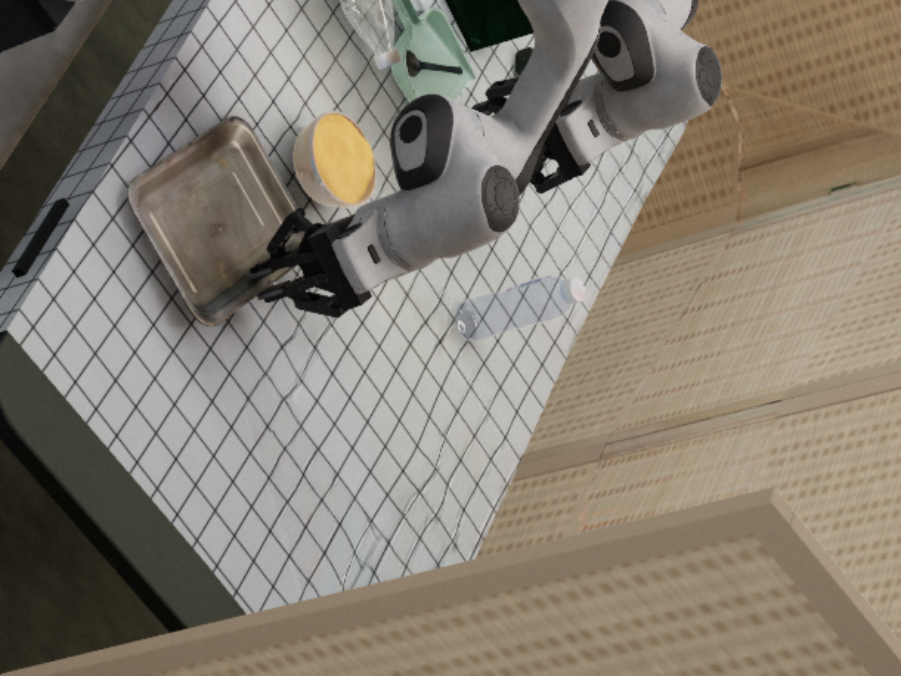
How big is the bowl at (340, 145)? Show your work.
Physical span ≈ 11.0 cm
Edges: (318, 116), (348, 206)
Span in the image = √((348 − 318)² + (206 − 116)²) = 95 px
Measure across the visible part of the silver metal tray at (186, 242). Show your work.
Physical span ≈ 18.5 cm
Edges: (180, 149), (262, 291)
Span in the image = √((262 − 180)² + (291 − 149)²) = 164 px
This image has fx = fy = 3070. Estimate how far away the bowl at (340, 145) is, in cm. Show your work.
Distance from the camera = focal length × physical span / span in the image = 3070 × 11.0 / 95 = 355.5 cm
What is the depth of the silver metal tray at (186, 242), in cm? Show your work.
Distance from the camera = focal length × physical span / span in the image = 3070 × 18.5 / 164 = 346.3 cm
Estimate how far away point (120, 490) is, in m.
3.25
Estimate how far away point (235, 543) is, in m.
3.38
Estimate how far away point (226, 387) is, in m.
3.43
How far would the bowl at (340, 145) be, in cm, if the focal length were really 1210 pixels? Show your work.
Distance from the camera = focal length × physical span / span in the image = 1210 × 11.0 / 95 = 140.1 cm
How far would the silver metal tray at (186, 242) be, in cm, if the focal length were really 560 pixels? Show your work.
Distance from the camera = focal length × physical span / span in the image = 560 × 18.5 / 164 = 63.2 cm
